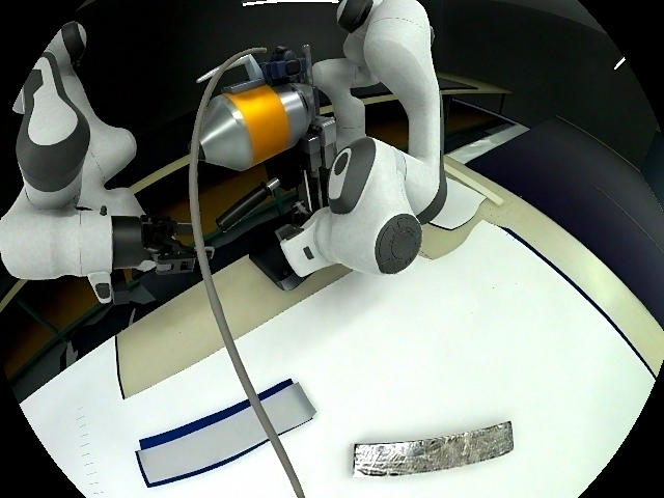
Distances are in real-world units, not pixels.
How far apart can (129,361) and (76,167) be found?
48.0 centimetres

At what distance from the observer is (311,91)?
0.352 meters

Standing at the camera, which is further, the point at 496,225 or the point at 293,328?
the point at 496,225

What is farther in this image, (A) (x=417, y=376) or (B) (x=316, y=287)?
(B) (x=316, y=287)

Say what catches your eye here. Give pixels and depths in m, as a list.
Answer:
- grey metal bar (413, 452): 0.246 m
- grey cord (194, 149): 0.169 m
- light grey strip (203, 444): 0.273 m

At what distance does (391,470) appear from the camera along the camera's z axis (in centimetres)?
23.2

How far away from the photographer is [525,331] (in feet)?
1.232

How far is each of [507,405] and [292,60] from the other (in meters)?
0.660

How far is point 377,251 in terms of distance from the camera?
0.807 feet

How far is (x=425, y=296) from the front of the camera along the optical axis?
467 mm

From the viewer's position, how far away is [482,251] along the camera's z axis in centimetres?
53.3

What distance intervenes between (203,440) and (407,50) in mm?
694

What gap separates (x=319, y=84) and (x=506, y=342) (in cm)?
84.6

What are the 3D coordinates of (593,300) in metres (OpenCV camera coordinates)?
(0.752, 0.148, 0.383)

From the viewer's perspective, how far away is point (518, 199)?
691mm

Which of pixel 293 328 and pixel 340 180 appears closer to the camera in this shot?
pixel 340 180

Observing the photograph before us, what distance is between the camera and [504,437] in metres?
0.228

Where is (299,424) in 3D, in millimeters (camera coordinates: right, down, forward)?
(-52, 278, 309)
